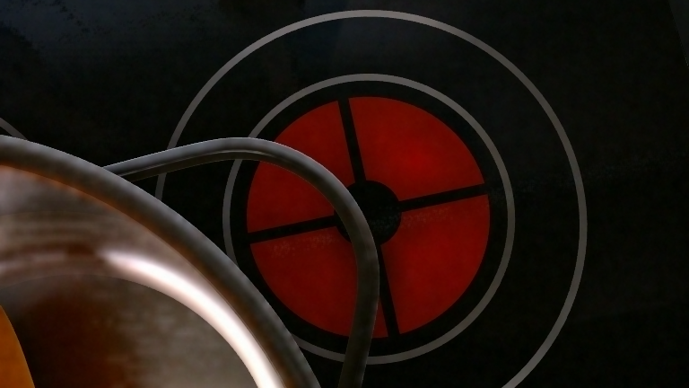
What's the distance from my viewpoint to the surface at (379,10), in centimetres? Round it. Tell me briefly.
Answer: In camera coordinates, the surface at (379,10) has a depth of 14 cm.
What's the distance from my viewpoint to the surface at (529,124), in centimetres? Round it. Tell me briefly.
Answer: In camera coordinates, the surface at (529,124) has a depth of 13 cm.
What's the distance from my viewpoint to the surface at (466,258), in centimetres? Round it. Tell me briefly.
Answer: In camera coordinates, the surface at (466,258) has a depth of 13 cm.
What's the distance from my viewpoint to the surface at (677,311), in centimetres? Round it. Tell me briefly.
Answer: In camera coordinates, the surface at (677,311) has a depth of 12 cm.
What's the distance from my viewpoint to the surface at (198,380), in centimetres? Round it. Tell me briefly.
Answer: In camera coordinates, the surface at (198,380) has a depth of 12 cm.
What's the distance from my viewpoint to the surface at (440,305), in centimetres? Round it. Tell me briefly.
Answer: In camera coordinates, the surface at (440,305) has a depth of 12 cm.
